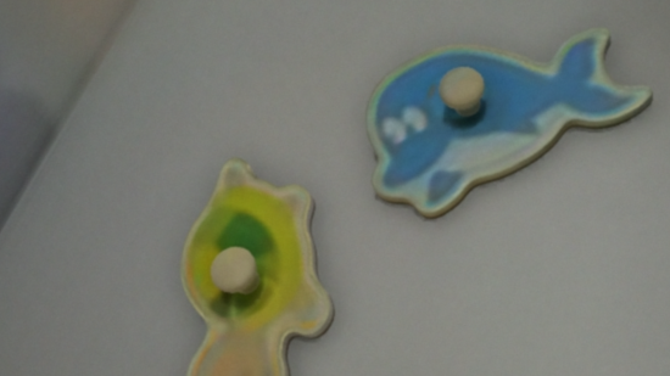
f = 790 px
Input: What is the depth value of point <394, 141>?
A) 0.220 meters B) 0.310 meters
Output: A
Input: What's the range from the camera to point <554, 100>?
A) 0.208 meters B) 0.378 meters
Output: A
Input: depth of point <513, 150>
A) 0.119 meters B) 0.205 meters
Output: B
